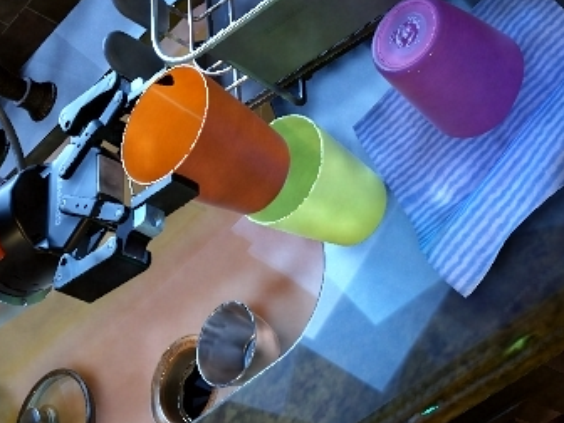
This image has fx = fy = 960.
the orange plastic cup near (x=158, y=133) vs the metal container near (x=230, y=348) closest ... the orange plastic cup
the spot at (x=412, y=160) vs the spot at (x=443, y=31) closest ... the spot at (x=443, y=31)
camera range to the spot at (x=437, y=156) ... 26 inches
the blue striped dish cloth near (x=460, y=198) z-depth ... 25 inches
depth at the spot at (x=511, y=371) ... 23 inches
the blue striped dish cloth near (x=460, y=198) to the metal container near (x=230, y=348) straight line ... 19 inches
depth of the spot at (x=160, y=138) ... 24 inches
